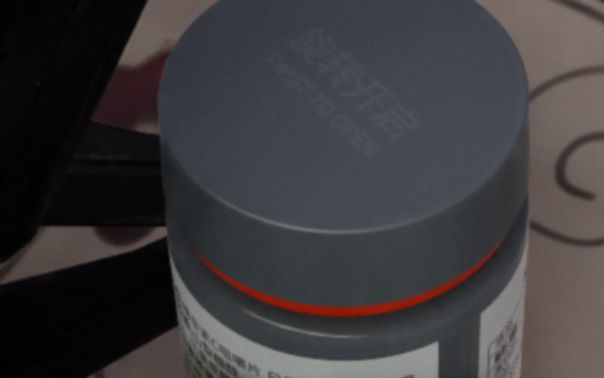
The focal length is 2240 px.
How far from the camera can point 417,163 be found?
29.7 centimetres

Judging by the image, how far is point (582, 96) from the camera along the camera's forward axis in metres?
0.443

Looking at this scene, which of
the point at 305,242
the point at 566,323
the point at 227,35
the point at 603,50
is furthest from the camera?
the point at 603,50

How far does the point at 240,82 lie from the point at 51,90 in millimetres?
60

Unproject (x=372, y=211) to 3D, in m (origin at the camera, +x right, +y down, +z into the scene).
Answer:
(0.009, 0.003, 0.292)

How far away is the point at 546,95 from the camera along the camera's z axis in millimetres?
445

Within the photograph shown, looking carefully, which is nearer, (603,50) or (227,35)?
(227,35)

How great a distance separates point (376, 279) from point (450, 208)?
0.56 inches

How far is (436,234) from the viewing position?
29.4 centimetres

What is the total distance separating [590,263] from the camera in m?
0.423

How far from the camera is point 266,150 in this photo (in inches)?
11.78

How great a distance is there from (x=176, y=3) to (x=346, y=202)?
0.180 meters

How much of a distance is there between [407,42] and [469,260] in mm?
32

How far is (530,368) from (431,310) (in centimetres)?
10.7

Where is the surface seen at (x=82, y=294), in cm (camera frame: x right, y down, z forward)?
(-3.6, 1.7, 36.4)

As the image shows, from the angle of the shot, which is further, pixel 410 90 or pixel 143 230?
pixel 143 230

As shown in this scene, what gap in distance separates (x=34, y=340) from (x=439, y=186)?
93mm

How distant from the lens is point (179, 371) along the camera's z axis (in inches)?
16.51

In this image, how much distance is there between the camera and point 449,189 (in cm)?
29.3

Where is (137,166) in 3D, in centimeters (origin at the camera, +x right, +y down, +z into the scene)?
(-2.5, -0.3, 33.9)

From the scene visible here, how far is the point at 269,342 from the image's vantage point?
0.310m

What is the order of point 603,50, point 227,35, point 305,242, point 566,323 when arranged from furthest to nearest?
point 603,50, point 566,323, point 227,35, point 305,242

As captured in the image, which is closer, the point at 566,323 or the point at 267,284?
the point at 267,284
